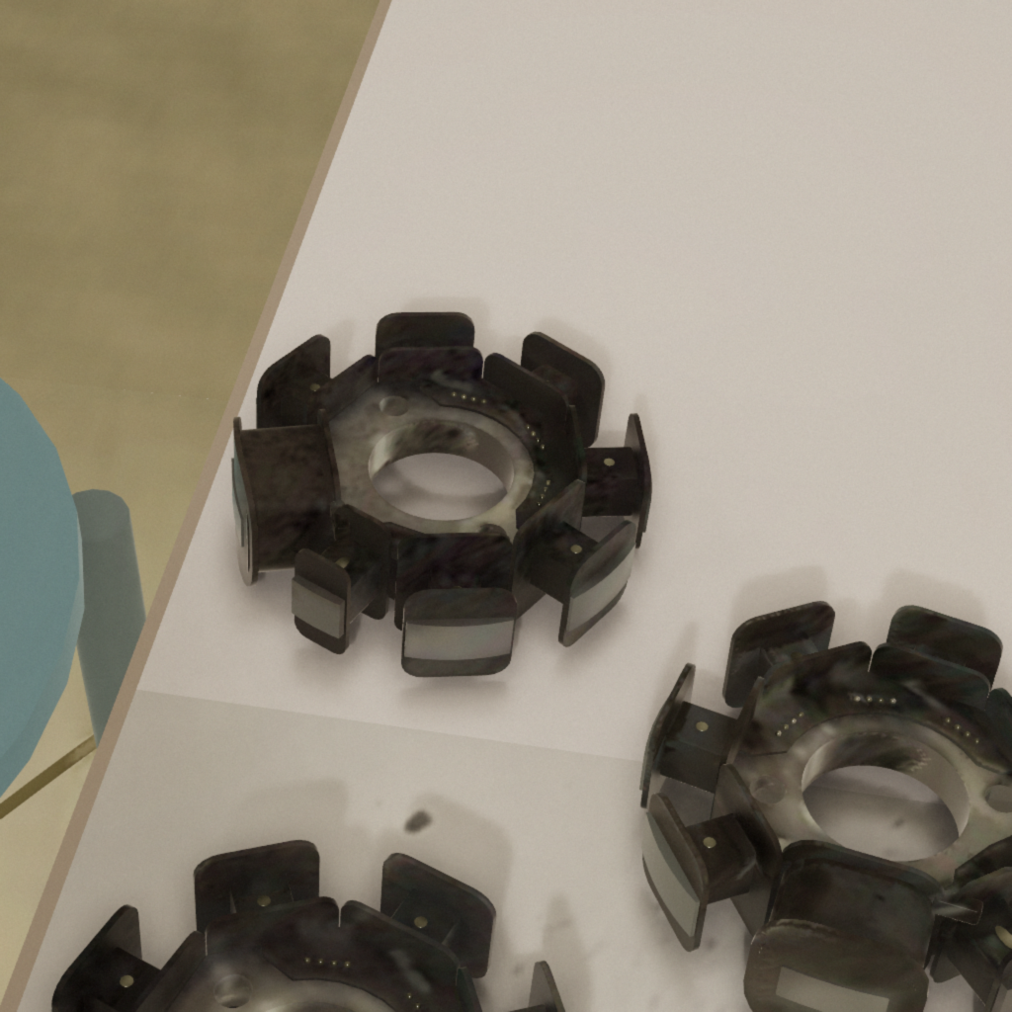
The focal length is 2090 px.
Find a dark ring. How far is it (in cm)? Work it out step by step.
Pixel: (462, 612)
Edges: (232, 494), (651, 494)
Span in pixels = 651 - 232 = 419 px
True span ≈ 8.5 cm
Distance = focal length · true span / span in pixels = 2090 · 8.5 / 419 = 42.4 cm
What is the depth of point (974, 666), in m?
0.397
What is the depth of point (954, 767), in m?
0.375
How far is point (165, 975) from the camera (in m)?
0.329
